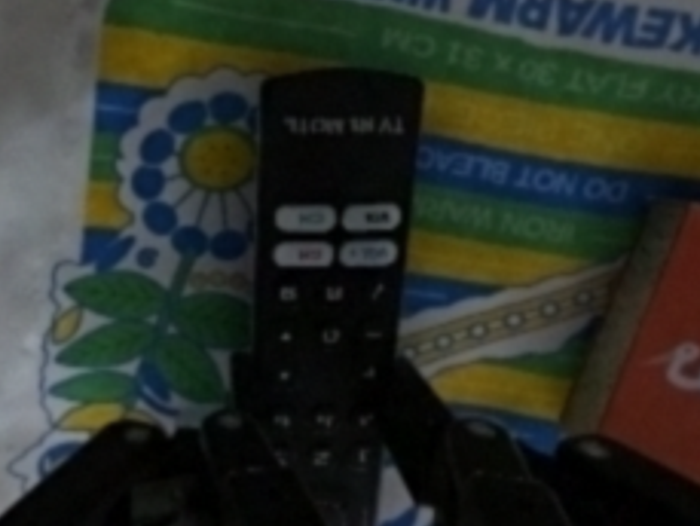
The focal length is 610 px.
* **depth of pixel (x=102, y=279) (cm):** 15.9
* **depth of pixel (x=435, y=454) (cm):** 13.7
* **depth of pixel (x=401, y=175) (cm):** 14.9
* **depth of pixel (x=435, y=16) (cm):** 16.3
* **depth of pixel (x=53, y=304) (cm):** 15.5
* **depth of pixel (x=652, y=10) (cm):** 17.6
